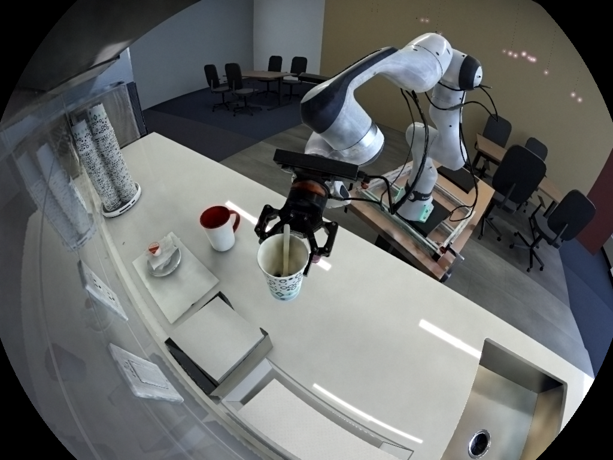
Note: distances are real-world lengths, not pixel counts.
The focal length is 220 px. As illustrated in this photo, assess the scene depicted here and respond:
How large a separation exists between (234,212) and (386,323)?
20.29 inches

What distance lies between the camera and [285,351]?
17.89 inches

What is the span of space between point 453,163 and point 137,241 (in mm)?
1127

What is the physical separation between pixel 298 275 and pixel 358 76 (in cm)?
35.7

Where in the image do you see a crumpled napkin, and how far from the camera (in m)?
(169,250), 0.551 m

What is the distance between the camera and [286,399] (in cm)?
24.6

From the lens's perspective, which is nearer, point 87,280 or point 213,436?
point 213,436

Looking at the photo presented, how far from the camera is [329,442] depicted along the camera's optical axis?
20.1cm

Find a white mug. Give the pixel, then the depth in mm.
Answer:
(221, 240), 595 mm

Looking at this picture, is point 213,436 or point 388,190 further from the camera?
point 388,190

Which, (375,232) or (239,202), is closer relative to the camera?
(239,202)

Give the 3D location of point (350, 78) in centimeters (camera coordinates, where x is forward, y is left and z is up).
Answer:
(31.8, -7.5, 26.0)

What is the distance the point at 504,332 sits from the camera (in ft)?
1.50

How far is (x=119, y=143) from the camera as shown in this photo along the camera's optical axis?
46.07 inches

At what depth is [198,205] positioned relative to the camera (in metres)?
0.77

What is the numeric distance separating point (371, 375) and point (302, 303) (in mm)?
247

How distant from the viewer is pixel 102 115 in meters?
0.49

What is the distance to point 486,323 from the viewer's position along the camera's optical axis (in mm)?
486

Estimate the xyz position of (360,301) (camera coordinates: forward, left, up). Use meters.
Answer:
(0.551, -0.139, -0.186)

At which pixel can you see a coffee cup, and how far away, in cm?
(272, 251), 39.3 cm
